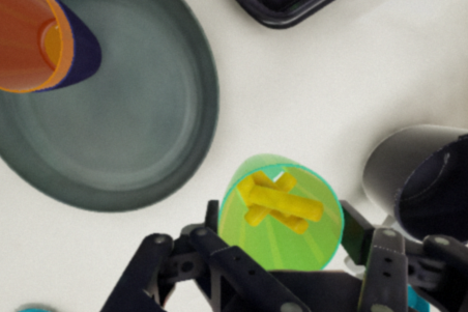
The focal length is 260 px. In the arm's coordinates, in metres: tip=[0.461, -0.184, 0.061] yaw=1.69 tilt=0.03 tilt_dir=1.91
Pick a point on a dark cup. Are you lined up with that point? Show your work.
Dark cup: pixel (84, 47)
Where the gripper would land: (272, 205)
Error right in the image ≈ -0.145 m
Error up in the image ≈ 0.107 m
Image right, in the arm's axes = (cos(yaw), sin(yaw)) = (cos(1.69), sin(1.69)) = (-0.119, 0.993)
Image up, in the arm's axes = (-sin(yaw), cos(yaw)) = (-0.993, -0.119)
Move = error right * image right + error up * image up = -0.145 * (-0.119, 0.993) + 0.107 * (-0.993, -0.119) = (-0.089, -0.157) m
New position = tip + move = (0.461, -0.184) + (-0.089, -0.157) = (0.372, -0.341) m
Length of the move = sqrt((-0.089)^2 + (-0.157)^2) = 0.180 m
Lined up (within 0.02 m)? 0.180 >= 0.02, so no
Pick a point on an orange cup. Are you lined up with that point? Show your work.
Orange cup: pixel (30, 40)
Where the gripper would land: (272, 205)
Error right in the image ≈ -0.208 m
Error up in the image ≈ 0.118 m
Image right, in the arm's axes = (cos(yaw), sin(yaw)) = (cos(1.69), sin(1.69)) = (-0.119, 0.993)
Image up, in the arm's axes = (-sin(yaw), cos(yaw)) = (-0.993, -0.119)
Move = error right * image right + error up * image up = -0.208 * (-0.119, 0.993) + 0.118 * (-0.993, -0.119) = (-0.092, -0.221) m
New position = tip + move = (0.461, -0.184) + (-0.092, -0.221) = (0.369, -0.405) m
Length of the move = sqrt((-0.092)^2 + (-0.221)^2) = 0.239 m
Lined up (within 0.02 m)? 0.239 >= 0.02, so no
